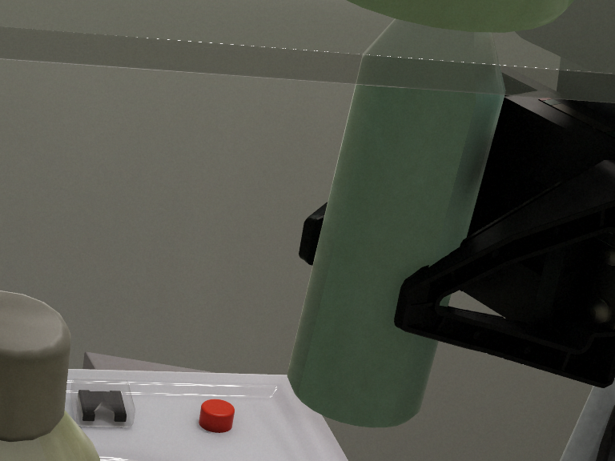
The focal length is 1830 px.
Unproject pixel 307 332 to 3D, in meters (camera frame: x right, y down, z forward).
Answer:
(0.000, 0.029, 0.525)

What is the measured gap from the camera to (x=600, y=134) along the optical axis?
1.808ft

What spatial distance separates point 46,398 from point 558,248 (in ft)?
0.657

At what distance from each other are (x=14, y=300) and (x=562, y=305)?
20.6 cm

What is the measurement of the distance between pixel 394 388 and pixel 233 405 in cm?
105.0

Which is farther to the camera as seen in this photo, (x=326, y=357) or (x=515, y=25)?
(x=326, y=357)

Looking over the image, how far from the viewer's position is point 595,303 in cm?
53.9

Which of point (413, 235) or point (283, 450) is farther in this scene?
point (283, 450)

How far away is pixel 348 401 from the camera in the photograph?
20.51 inches

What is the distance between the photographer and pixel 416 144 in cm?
49.1

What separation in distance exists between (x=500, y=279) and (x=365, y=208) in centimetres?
9.4

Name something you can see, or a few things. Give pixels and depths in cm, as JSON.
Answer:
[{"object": "clear rectangular case", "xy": [101, 410], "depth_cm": 148.7}]

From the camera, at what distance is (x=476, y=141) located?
0.496 m

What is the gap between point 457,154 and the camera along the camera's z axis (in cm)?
49.4

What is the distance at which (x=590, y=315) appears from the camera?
541mm

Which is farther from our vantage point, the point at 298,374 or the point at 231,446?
the point at 231,446

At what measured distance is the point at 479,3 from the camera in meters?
0.356

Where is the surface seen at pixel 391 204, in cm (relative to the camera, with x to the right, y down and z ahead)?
(2.3, -0.7, 49.8)
